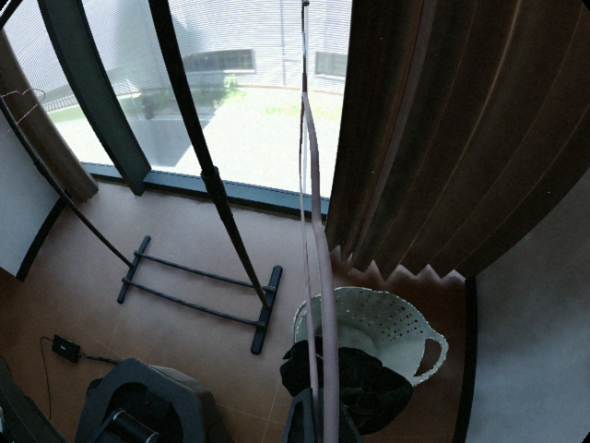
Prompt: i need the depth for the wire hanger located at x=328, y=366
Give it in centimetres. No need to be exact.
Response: That's 5cm.

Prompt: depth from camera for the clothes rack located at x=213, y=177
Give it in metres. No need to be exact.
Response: It's roughly 0.33m from the lens.

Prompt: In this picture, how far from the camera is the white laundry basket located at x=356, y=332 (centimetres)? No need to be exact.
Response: Close to 89cm.

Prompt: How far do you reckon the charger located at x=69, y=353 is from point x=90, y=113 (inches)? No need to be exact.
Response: ~45in

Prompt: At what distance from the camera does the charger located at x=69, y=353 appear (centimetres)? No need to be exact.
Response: That's 73cm.

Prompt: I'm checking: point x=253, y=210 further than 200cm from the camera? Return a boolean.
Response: false

